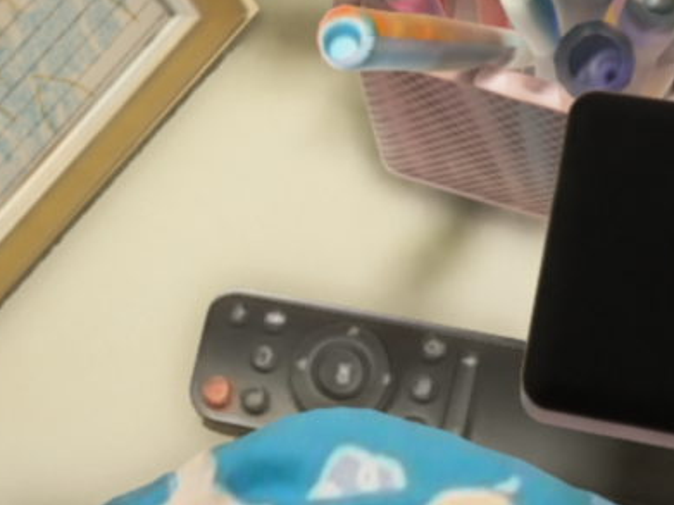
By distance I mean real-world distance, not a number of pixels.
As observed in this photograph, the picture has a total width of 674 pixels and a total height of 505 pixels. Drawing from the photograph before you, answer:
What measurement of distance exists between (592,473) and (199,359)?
0.360ft

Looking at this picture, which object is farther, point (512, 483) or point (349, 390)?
point (349, 390)

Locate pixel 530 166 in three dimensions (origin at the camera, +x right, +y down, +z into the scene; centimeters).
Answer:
(4.9, -2.2, 29.2)

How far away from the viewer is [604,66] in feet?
0.66

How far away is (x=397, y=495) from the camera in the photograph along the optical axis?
29.1 centimetres

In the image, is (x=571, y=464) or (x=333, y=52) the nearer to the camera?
(x=333, y=52)

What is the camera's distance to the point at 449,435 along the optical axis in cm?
29.8

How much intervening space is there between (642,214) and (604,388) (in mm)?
22

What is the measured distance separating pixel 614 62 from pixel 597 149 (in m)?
0.06

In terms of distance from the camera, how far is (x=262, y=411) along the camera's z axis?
0.32 meters

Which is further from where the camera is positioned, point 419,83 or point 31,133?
point 31,133

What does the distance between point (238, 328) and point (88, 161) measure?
0.07m

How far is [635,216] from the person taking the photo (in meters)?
0.14

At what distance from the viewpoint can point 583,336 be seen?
0.455ft

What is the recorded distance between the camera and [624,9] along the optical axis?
21.9 cm

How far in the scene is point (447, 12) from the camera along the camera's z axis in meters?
0.32

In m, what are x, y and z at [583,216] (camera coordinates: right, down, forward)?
(0.030, -0.004, 0.142)
